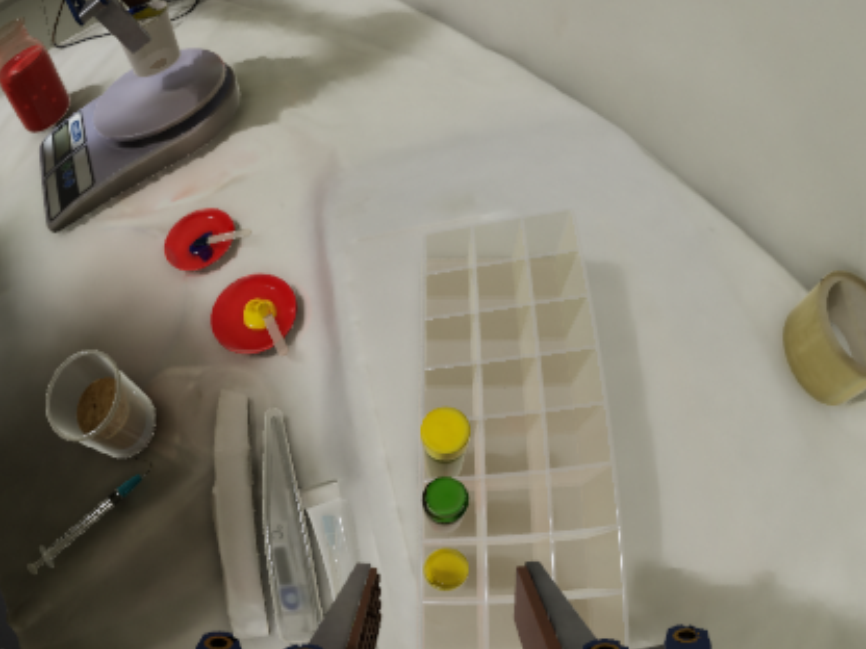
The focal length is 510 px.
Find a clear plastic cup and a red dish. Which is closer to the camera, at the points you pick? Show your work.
Clear plastic cup: at (121, 419), depth ≈ 24.8 cm
Red dish: at (232, 331), depth ≈ 32.5 cm
Compare the depths: 24.8 < 32.5
Closer: clear plastic cup
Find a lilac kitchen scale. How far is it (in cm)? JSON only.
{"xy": [123, 134], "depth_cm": 38.6}
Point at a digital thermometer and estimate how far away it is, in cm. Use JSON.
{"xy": [288, 539], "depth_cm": 24.4}
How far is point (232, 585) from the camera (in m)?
0.234
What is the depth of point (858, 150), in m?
0.253
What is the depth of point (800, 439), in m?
0.279
